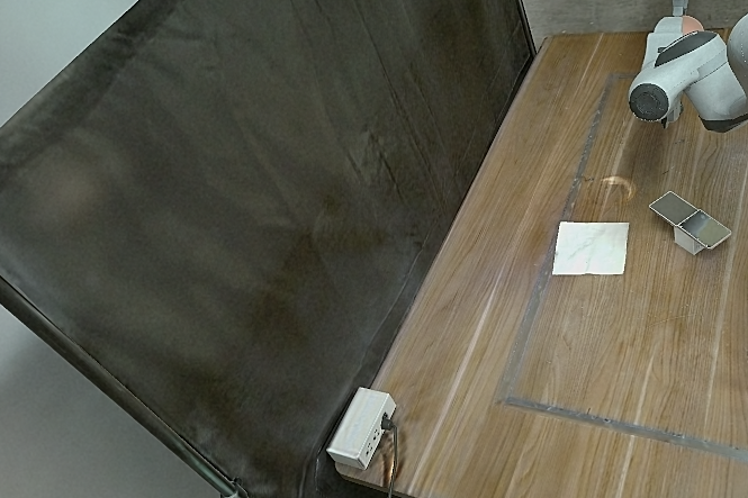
**Does the white napkin measure less than 0.27 ft from side to side? (yes/no)**
no

**Distance between the white napkin at (602,246) and the open compact mirror at (688,224) please
I need it in feet. Tell me briefly.**
Somewhere around 0.6 ft.

